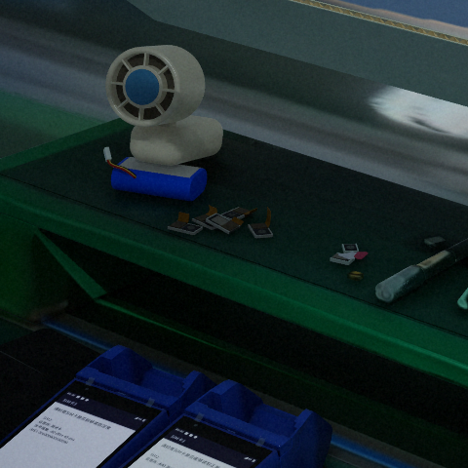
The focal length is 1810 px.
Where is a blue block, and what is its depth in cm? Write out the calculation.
Location: (144, 175)
Opposite edges: (113, 168), (204, 188)
Apparent span = sqrt((204 - 113)**2 + (188 - 168)**2) = 93 px
True span ~ 7.3 cm
Distance = focal length * true span / apparent span = 1810 * 7.3 / 93 = 142.1 cm
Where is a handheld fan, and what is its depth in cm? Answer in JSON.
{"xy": [136, 87], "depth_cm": 137.8}
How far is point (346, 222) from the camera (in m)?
1.398
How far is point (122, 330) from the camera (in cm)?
144.9
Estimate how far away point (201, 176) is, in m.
1.429
